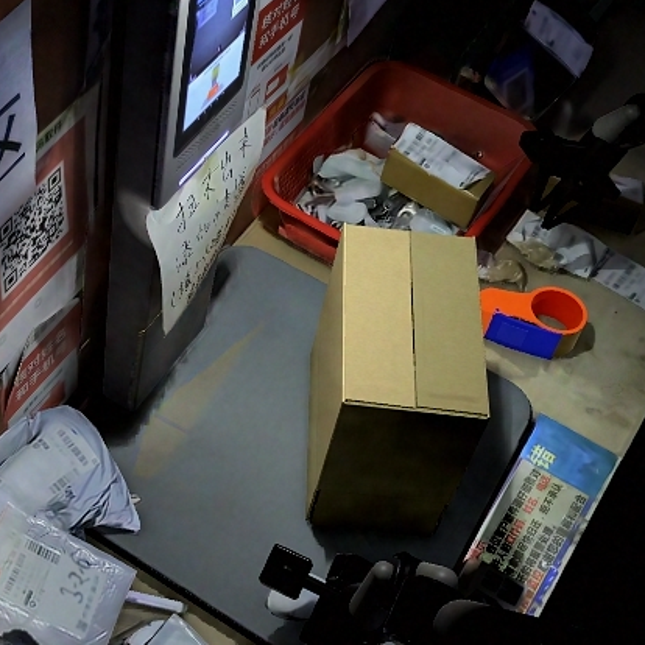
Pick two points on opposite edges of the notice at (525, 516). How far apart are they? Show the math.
Real span ~ 10.7 cm
Opposite edges: (495, 501), (576, 543)
Span in pixels = sqrt((576 - 495)**2 + (543 - 501)**2) = 91 px
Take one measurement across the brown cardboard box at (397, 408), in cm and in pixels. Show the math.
Real span ~ 35.7 cm
Opposite edges: (384, 532), (416, 232)
Span in pixels = sqrt((416 - 384)**2 + (532 - 232)**2) = 302 px
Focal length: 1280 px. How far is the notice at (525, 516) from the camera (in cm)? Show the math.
Depth = focal length * real span / span in pixels = 1280 * 10.7 / 91 = 150.5 cm
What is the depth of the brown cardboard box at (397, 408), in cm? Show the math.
Depth = focal length * real span / span in pixels = 1280 * 35.7 / 302 = 151.3 cm
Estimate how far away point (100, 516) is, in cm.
148.8
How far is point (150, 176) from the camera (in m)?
1.304
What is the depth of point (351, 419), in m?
1.364
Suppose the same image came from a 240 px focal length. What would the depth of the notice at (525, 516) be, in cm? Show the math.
Depth = focal length * real span / span in pixels = 240 * 10.7 / 91 = 28.2 cm
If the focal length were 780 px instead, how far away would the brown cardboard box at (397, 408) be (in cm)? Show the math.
Depth = focal length * real span / span in pixels = 780 * 35.7 / 302 = 92.2 cm
